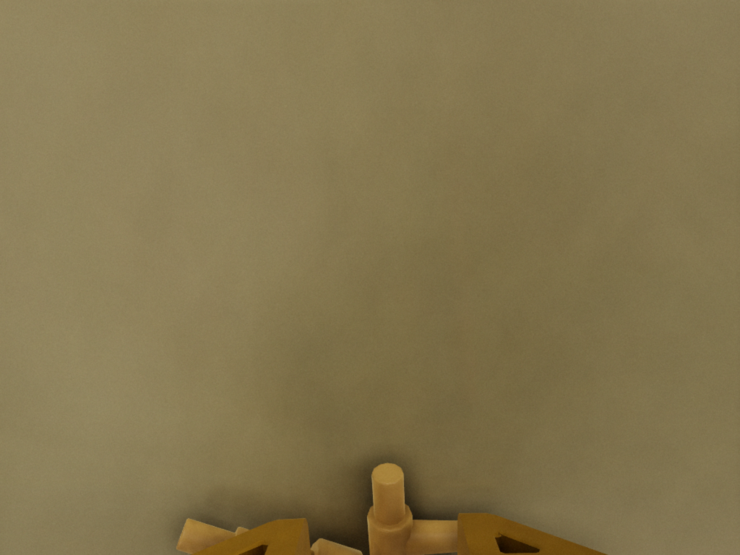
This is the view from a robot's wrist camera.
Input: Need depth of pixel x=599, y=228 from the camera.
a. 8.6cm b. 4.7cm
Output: a.
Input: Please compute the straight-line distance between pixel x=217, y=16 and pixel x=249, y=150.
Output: 1.6cm.
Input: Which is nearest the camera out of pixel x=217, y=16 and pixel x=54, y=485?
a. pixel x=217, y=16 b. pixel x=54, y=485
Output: a.
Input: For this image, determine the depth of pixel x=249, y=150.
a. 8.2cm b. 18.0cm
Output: a.
